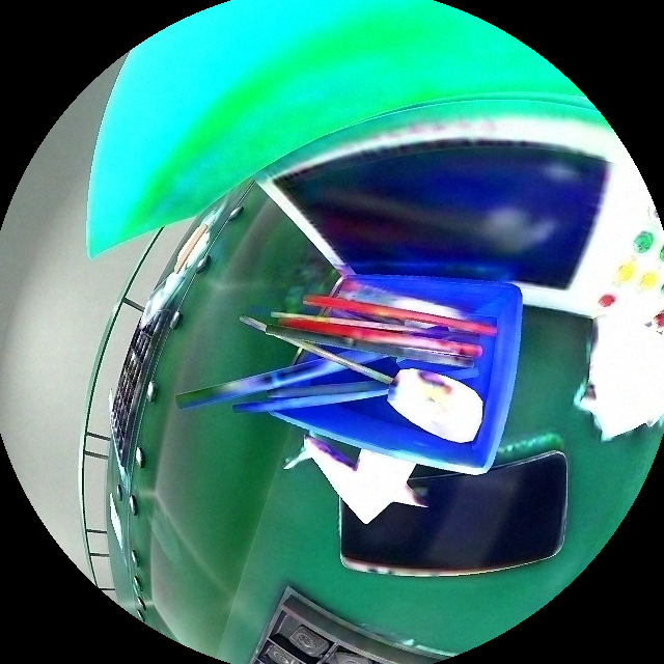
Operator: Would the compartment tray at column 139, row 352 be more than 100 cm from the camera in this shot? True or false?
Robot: False
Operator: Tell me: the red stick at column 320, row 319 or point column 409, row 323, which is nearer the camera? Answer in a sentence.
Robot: In this photo, of the red stick at column 320, row 319 and point column 409, row 323, the one closer to the camera is the red stick at column 320, row 319.
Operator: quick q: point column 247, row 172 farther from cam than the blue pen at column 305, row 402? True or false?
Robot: False
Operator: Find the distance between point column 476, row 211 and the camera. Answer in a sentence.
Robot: From the lens, point column 476, row 211 is about 8.9 cm away.
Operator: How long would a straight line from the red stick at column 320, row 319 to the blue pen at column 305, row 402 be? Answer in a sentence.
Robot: The red stick at column 320, row 319 and the blue pen at column 305, row 402 are 5.4 cm apart.
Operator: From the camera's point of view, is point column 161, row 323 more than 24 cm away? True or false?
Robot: True
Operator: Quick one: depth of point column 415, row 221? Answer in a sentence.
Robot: The z-distance from the camera to point column 415, row 221 is 11.3 cm.
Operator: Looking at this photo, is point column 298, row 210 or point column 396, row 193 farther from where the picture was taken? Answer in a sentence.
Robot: For point column 298, row 210 versus point column 396, row 193, the deeper object is point column 298, row 210.
